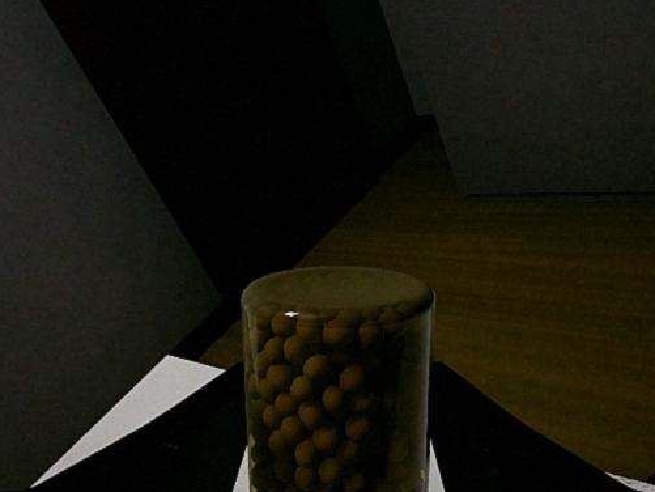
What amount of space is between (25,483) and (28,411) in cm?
18.4

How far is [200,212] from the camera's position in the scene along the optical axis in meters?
1.856

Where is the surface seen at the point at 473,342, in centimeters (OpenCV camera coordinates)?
(35.6, 23.4, 146.0)

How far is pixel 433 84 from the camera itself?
1.832 metres

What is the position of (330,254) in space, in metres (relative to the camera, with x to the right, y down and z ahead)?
(0.011, 0.032, 2.115)

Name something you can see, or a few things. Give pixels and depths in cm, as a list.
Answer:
- clear jar (351, 331): 12.7 cm

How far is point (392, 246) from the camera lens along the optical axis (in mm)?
1992

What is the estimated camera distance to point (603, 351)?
1275 millimetres

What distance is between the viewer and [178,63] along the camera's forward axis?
5.865ft

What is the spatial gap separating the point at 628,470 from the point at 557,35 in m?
1.039

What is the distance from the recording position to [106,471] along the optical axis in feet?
0.345

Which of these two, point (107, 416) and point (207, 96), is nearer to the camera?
point (107, 416)

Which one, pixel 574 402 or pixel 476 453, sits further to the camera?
pixel 574 402

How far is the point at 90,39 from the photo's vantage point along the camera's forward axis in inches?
63.19

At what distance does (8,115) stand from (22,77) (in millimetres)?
99

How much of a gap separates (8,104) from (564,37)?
1341 mm

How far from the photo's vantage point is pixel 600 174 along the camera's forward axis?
1.675 metres
